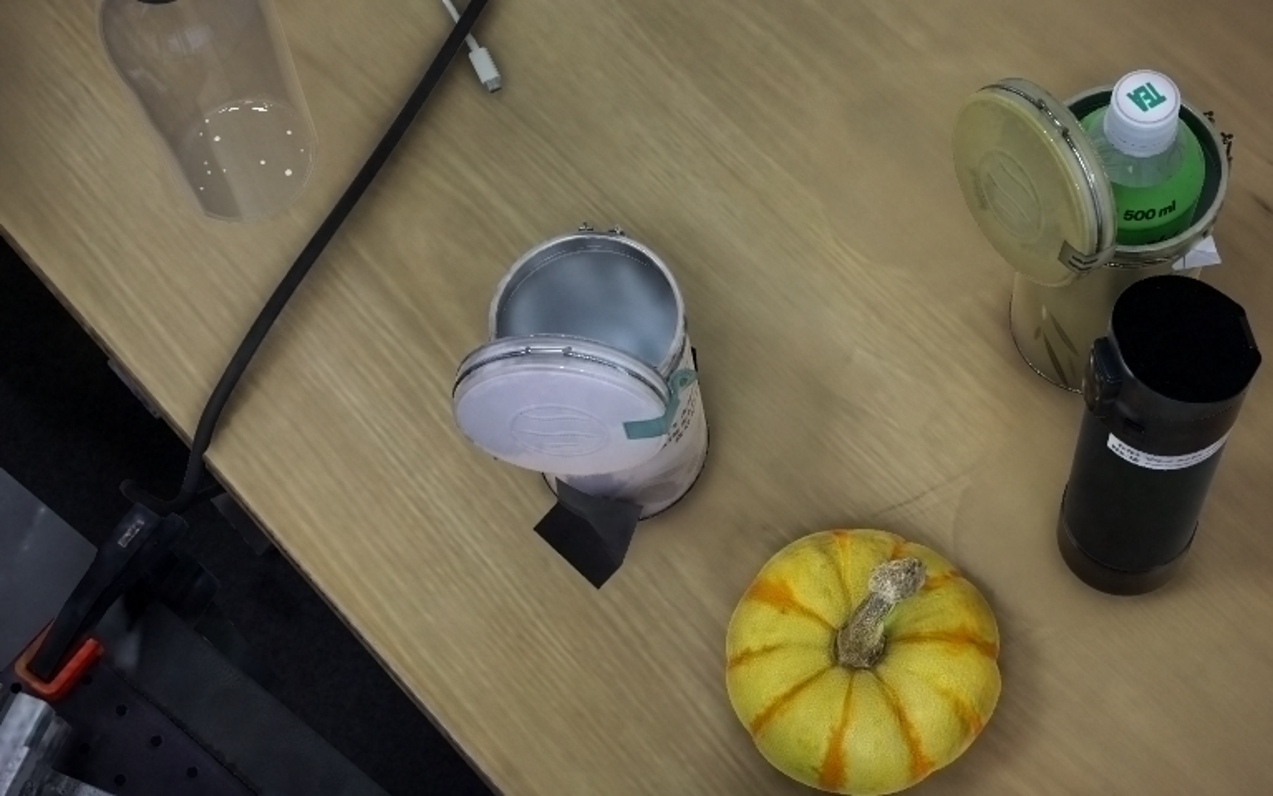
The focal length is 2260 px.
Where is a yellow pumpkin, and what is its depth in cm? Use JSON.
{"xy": [866, 710], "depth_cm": 103.1}
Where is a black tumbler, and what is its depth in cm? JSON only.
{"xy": [1151, 534], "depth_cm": 103.8}
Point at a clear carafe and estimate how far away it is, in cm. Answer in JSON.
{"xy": [217, 140], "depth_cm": 115.6}
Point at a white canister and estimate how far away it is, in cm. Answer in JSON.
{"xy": [549, 388], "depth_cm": 93.2}
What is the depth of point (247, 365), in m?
1.210
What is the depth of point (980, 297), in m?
1.189
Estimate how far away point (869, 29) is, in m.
1.265
